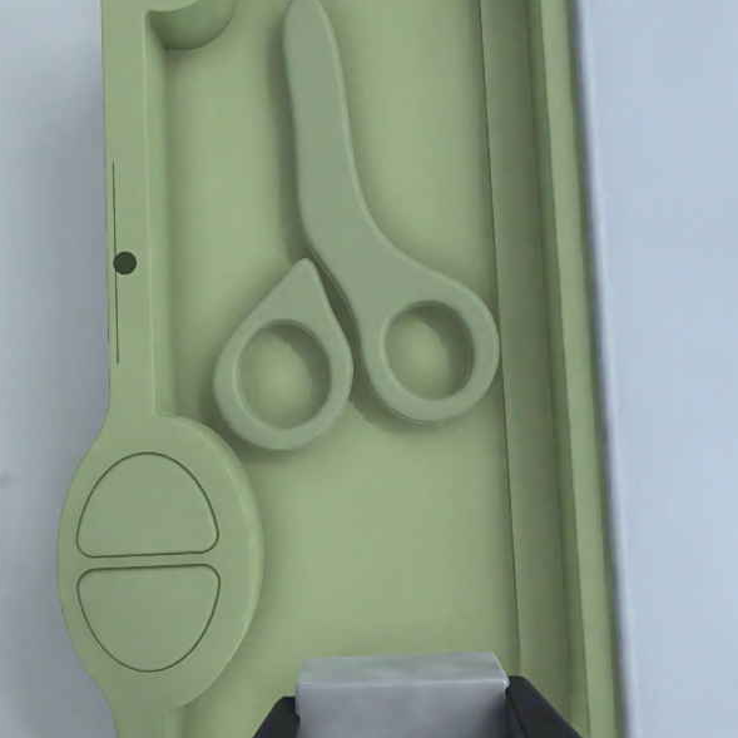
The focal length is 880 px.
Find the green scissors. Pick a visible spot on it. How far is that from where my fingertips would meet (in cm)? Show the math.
Where the fingertips would meet: at (402, 726), depth ≈ 10.9 cm
Green scissors: at (310, 49), depth ≈ 17.6 cm
Forward = object depth − fingertip depth = 17.6 − 10.9 = 6.7 cm
Right of the fingertips ≈ -1.5 cm
Down from the fingertips ≈ -10.8 cm
Total distance = √(forward² + right² + down²) = √(6.7² + (-1.5)² + (-10.8)²) = 12.8 cm
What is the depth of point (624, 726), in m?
0.153
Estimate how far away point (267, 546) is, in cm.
17.5
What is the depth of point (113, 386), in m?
0.161
